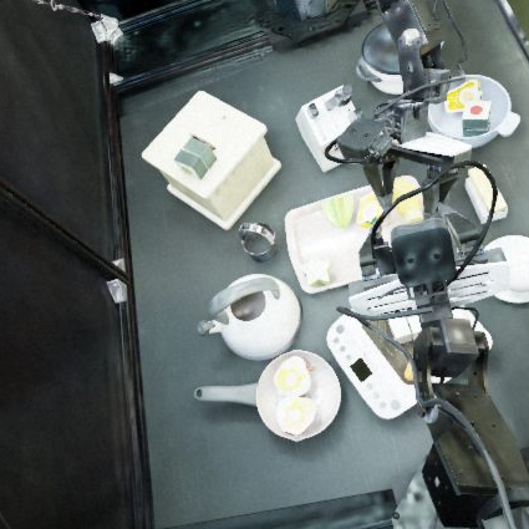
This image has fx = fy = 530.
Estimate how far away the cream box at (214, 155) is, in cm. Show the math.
True size ≈ 18.2 cm
Opposite edges: (171, 120), (258, 192)
Size in pixels = √((258 - 171)² + (192 - 120)²) = 113 px
Distance = focal length × true size / size in pixels = 530 × 18.2 / 113 = 85.4 cm
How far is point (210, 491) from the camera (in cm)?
72.3
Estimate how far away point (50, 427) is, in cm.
60.5
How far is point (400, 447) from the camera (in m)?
0.691
